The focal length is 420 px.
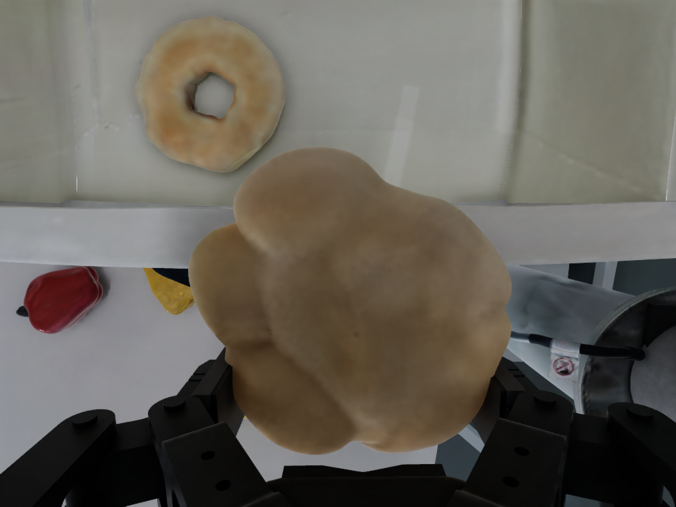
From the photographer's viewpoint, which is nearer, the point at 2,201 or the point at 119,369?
the point at 2,201

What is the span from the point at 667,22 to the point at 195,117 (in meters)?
0.262

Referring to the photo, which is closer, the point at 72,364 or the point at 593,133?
the point at 593,133

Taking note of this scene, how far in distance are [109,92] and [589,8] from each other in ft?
1.032

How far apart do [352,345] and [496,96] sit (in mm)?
262

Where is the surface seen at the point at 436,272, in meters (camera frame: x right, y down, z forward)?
(0.024, 0.005, 0.104)

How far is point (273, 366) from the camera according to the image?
120mm

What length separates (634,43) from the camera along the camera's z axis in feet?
0.612

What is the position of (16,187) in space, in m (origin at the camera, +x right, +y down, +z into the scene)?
(-0.208, -0.043, 0.269)

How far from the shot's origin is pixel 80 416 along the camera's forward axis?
95mm

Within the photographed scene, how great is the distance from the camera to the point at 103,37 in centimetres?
30.4

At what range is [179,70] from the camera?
28.5 cm

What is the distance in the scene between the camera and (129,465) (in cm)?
9.4

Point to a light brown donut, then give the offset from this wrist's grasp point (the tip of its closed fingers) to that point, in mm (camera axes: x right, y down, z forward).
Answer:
(183, 41), offset (-111, -184, 136)

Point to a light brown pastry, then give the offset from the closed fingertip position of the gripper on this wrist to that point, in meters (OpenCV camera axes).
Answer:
[316,261], offset (-0.011, -0.038, -0.040)

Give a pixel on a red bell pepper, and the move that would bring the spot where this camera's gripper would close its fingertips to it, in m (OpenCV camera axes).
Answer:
(80, 290), offset (-0.278, -0.001, 0.293)

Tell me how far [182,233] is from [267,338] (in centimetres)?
7.7

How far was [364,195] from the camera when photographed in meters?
0.102

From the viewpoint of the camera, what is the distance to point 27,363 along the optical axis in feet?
1.650

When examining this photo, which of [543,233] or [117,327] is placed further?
[117,327]
